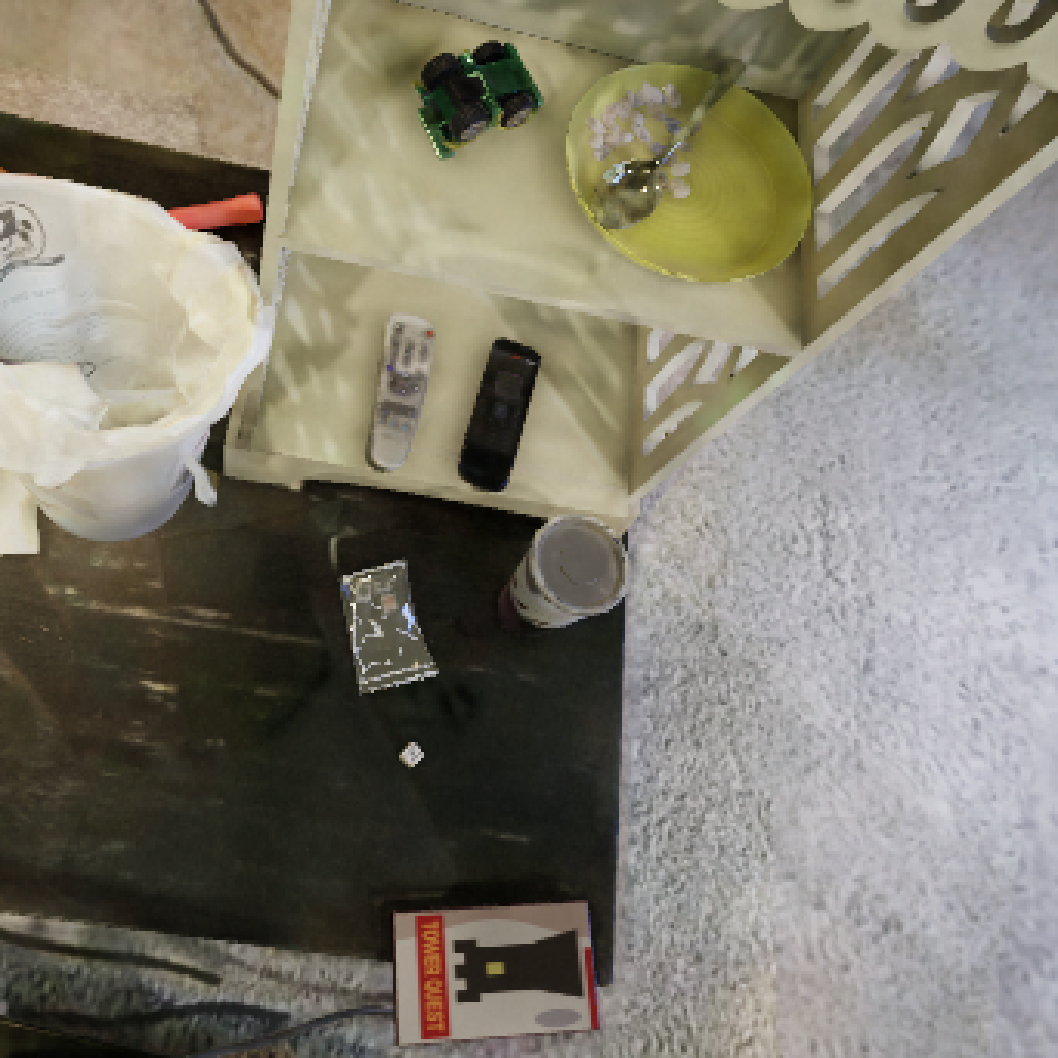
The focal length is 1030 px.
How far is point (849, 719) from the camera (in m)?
1.47
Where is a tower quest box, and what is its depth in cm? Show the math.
Location: (450, 951)
Edge pixels: (393, 979), (593, 963)
Size in pixels = sqrt((593 - 393)^2 + (979 - 963)^2) = 201 px
True size ≈ 18.0 cm
Distance from the camera = focal length * true size / size in pixels = 1030 * 18.0 / 201 = 92.2 cm
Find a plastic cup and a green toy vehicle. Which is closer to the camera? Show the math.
Plastic cup: at (592, 558), depth ≈ 89.7 cm
Green toy vehicle: at (450, 116), depth ≈ 69.7 cm
Depths: 69.7 < 89.7
Closer: green toy vehicle
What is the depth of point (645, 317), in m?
0.70
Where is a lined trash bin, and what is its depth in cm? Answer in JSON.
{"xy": [29, 344], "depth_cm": 85.2}
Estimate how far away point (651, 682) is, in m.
1.43
